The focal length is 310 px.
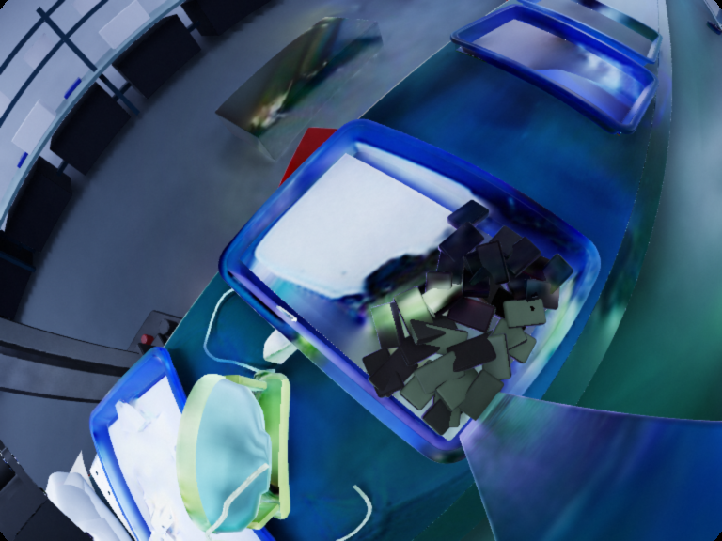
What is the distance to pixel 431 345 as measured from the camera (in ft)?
0.871

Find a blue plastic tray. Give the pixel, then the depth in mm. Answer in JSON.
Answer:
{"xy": [158, 355], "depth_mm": 316}

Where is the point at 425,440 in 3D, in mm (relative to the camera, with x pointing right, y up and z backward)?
(56, -148, -234)

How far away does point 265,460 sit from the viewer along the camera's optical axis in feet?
0.655

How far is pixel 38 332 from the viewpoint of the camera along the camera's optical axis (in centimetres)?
41.0

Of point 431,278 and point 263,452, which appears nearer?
point 263,452

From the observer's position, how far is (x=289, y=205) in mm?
363

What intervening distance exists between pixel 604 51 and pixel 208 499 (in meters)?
0.823

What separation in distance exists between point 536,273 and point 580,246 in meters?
0.059

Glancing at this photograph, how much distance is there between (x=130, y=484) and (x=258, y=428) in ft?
1.116

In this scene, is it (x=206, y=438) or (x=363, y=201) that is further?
(x=363, y=201)

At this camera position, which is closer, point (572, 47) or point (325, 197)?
point (325, 197)

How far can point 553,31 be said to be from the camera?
40.5 cm

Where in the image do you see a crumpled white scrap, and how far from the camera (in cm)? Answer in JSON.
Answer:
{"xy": [157, 518], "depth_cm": 25.3}

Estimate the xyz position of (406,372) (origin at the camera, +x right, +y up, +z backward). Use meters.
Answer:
(0.041, -0.091, -0.261)

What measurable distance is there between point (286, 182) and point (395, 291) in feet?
0.604

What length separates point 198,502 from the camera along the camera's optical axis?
0.135m

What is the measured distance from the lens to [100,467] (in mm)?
324

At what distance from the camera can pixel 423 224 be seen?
32.2 cm
